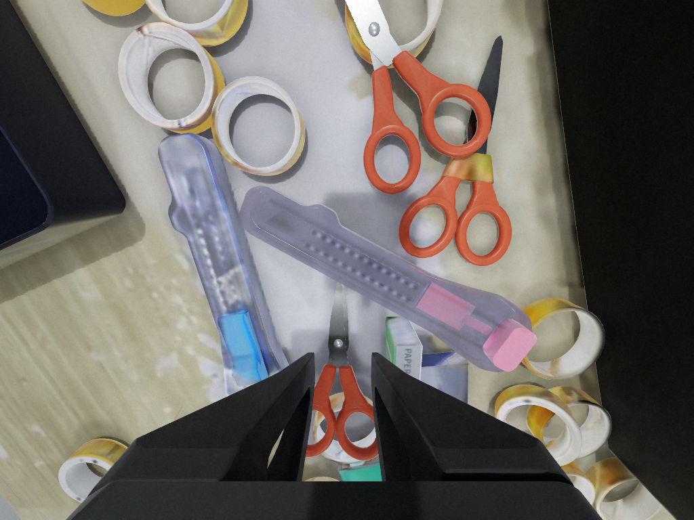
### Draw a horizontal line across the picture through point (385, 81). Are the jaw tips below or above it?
In the picture, the jaw tips are below point (385, 81).

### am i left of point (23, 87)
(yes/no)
no

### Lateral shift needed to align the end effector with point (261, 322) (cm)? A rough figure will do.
Looks like 4 cm left.

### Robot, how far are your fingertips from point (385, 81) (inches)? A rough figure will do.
It measures 5 in.

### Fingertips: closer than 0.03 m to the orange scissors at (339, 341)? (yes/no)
yes

